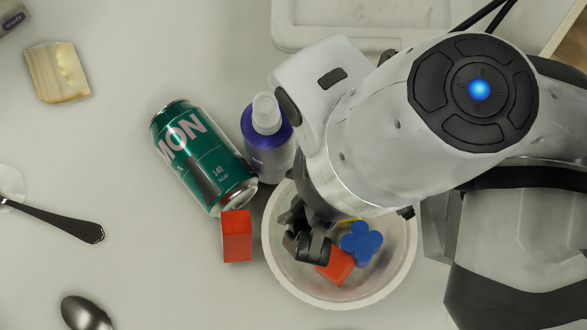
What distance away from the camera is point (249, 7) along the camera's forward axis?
1.032 metres

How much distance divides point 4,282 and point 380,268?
1.276 ft

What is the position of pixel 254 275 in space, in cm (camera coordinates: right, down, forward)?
(-4.0, 11.5, 95.1)

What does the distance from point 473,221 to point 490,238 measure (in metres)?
0.020

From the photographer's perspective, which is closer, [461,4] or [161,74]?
[461,4]

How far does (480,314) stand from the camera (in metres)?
0.526

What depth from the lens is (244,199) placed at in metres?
0.958

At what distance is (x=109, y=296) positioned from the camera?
946 millimetres

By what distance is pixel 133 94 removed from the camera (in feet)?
3.298

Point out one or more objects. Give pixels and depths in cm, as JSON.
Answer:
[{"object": "blue clover-shaped block", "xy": [370, 242], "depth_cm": 90.9}, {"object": "pale yellow slab", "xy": [53, 87], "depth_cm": 100.0}, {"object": "metal fork", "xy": [97, 232], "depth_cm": 96.2}, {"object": "green soda can", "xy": [205, 171], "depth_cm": 91.6}, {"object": "red block", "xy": [234, 226], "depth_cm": 89.8}]

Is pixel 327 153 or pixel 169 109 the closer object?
pixel 327 153

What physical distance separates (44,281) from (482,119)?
1.985ft

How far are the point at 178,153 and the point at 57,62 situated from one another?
19.4 cm

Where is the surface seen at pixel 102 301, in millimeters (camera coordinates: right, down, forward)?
(-197, 141, 945)

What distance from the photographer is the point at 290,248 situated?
0.735 meters

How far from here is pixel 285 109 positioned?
63.7 centimetres

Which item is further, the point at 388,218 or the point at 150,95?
the point at 150,95

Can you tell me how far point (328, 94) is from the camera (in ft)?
2.037
